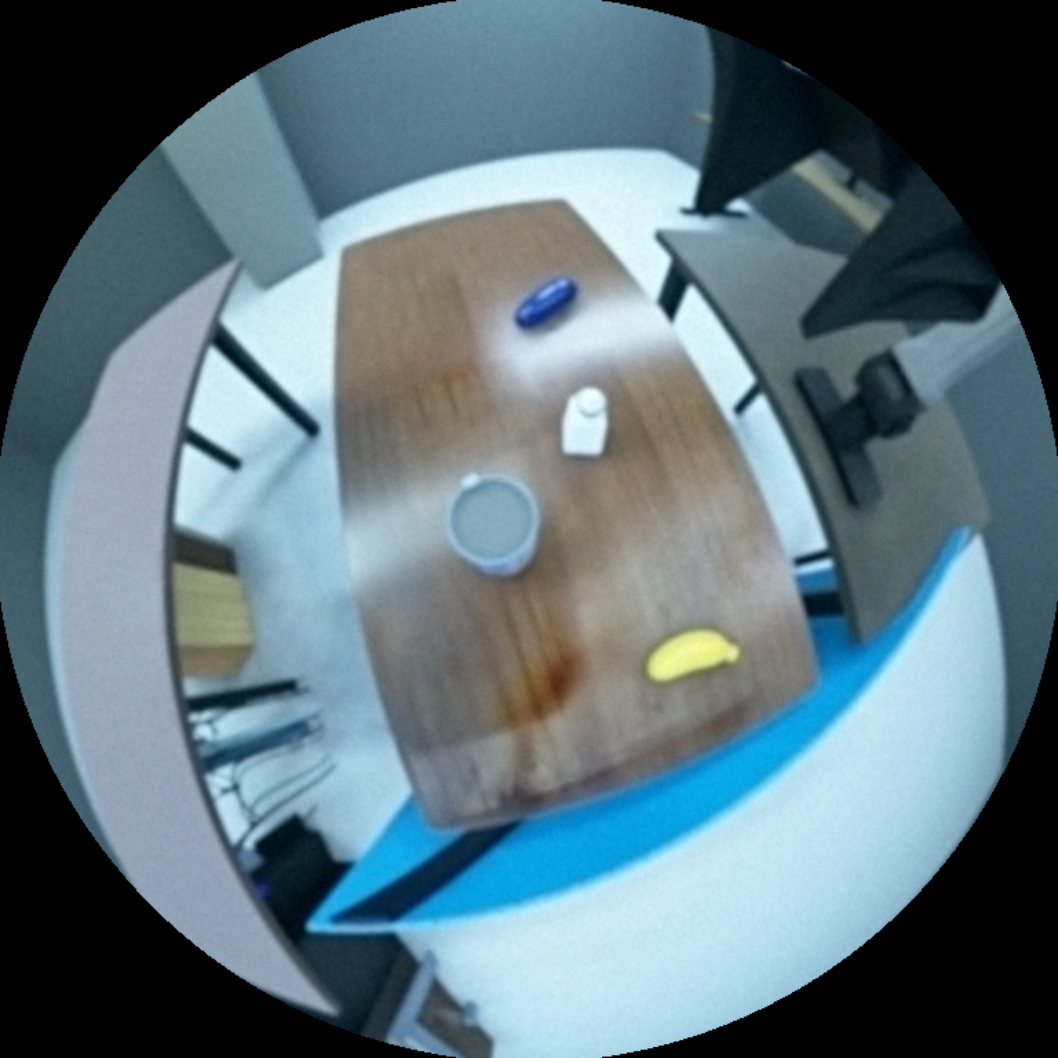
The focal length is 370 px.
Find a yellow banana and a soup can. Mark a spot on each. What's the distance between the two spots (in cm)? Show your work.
Yellow banana: at (666, 664), depth ≈ 29.6 cm
Soup can: at (498, 524), depth ≈ 27.5 cm
Difference in the image plane ≈ 19.0 cm
Depth difference = 29.6 - 27.5 = 2.1 cm
Straight-line distance = sqrt(difference in the image plane^2 + depth difference^2) = sqrt(19.0^2 + 2.1^2) = 19.1 cm
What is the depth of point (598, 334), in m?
0.412
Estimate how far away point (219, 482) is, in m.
1.185
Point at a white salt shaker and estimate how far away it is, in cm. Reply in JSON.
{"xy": [586, 408], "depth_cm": 30.5}
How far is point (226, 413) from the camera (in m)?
1.269
